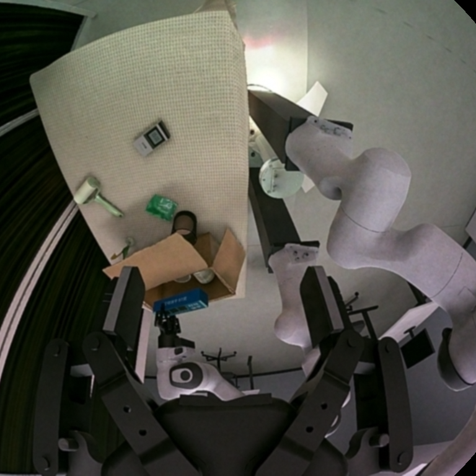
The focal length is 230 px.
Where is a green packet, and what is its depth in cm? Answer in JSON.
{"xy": [155, 208], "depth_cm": 76.0}
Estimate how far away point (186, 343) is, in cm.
68.6
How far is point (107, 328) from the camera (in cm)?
8.1
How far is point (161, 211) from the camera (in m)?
0.767
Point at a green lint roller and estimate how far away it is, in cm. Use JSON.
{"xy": [90, 188], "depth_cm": 65.1}
